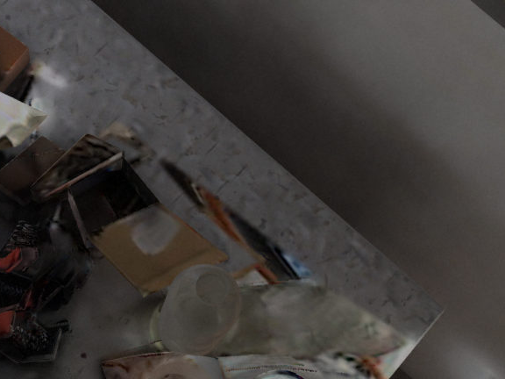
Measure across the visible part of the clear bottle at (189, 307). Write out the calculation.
True span ≈ 6.4 cm
Edges: (165, 298), (233, 324)
Span in the image = √((233 - 165)² + (324 - 298)²) = 73 px
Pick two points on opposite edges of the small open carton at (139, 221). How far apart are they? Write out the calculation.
True span ≈ 7.5 cm
Edges: (106, 256), (159, 202)
Span in the image = √((159 - 106)² + (256 - 202)²) = 76 px
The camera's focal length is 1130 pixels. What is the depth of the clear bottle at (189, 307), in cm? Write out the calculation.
Distance from the camera = focal length · true span / span in the image = 1130 · 6.4 / 73 = 99.1 cm
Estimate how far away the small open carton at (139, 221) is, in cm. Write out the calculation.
Distance from the camera = focal length · true span / span in the image = 1130 · 7.5 / 76 = 111.5 cm
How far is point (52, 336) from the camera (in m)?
1.107
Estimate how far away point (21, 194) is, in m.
1.125
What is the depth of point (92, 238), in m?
1.092
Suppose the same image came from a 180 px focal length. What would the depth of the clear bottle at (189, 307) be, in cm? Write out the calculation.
Distance from the camera = focal length · true span / span in the image = 180 · 6.4 / 73 = 15.8 cm
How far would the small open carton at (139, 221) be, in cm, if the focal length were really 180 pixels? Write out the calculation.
Distance from the camera = focal length · true span / span in the image = 180 · 7.5 / 76 = 17.8 cm
